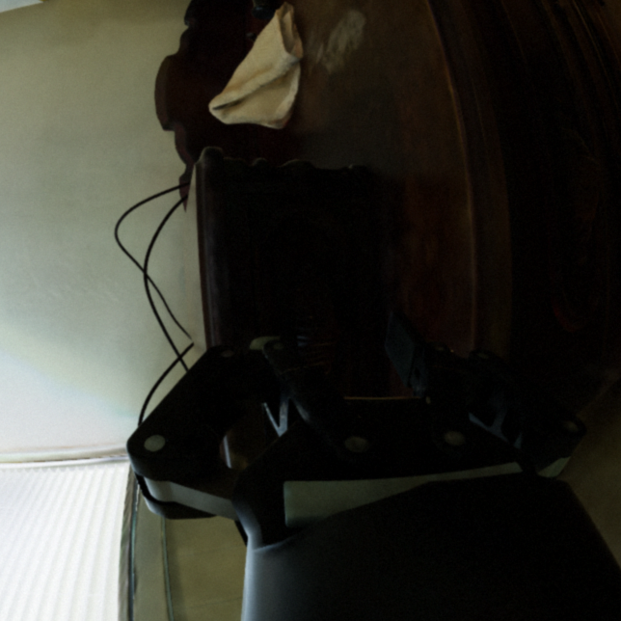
Is the shaving brush near (264, 2) less than 150 mm away from where the picture was taken?
A: No B: Yes
A
Is the black cable near (185, 367) less than 860 mm away from where the picture was taken?
A: No B: Yes
B
Is the white cloth near (271, 60) less than 210 mm away from where the picture was taken?
A: Yes B: No
B
Is pixel (534, 100) less than 80 mm away from where the picture was taken?
A: Yes B: No
B
Is pixel (482, 340) less than 300 mm away from where the picture was taken?
A: No B: Yes
B
